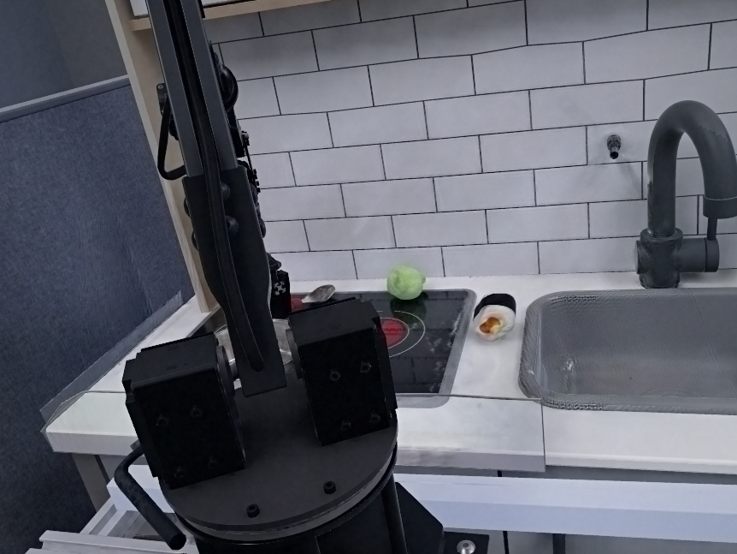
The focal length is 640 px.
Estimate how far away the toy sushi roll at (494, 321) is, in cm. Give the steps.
Real size ≈ 4.2 cm
Edge pixels: (494, 291), (494, 340)
Size in pixels = 340 - 291 = 49 px
Depth = focal length · real size / size in pixels = 640 · 4.2 / 49 = 54.9 cm
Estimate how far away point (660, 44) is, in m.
0.54
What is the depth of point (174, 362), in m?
0.24
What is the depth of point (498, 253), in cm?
66.5
